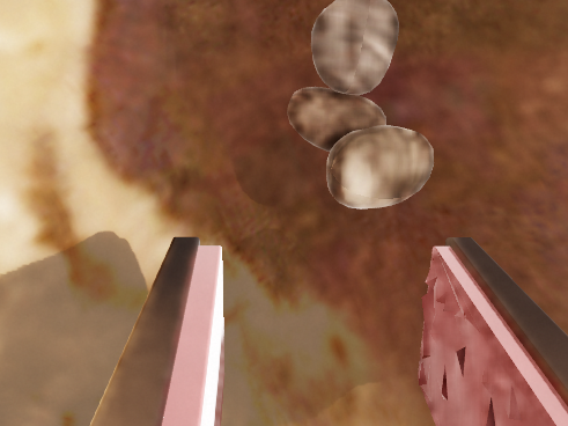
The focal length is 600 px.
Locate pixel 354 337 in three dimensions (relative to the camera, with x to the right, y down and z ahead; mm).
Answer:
(11, 20, 97)

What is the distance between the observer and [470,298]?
0.218 ft

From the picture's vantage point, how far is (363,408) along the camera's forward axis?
0.305 feet

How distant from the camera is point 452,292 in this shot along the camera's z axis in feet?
0.234

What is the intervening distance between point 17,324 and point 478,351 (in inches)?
2.51

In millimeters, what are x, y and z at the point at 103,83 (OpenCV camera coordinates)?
(-28, -20, 93)

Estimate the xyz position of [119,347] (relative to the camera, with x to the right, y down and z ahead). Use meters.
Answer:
(-0.025, 0.021, 0.091)

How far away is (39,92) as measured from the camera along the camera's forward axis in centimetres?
8.6

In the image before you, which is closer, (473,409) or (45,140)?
(473,409)

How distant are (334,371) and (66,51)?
0.064 m

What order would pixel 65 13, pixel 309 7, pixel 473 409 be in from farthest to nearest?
pixel 309 7 > pixel 65 13 > pixel 473 409

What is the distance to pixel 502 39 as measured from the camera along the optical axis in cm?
9.3

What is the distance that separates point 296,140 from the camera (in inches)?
4.36

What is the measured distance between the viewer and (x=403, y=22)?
102mm

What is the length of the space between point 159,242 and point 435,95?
0.173ft

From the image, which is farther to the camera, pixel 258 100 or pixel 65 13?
pixel 258 100

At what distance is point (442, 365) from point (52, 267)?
57 mm

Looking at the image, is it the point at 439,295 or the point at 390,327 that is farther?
the point at 390,327

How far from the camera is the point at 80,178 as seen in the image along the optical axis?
0.091 m

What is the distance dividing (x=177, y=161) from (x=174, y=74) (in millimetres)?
15

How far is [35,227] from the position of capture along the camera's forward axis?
0.088 metres

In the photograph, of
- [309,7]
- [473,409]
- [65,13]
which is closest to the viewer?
[473,409]

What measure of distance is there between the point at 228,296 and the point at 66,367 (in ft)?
0.089
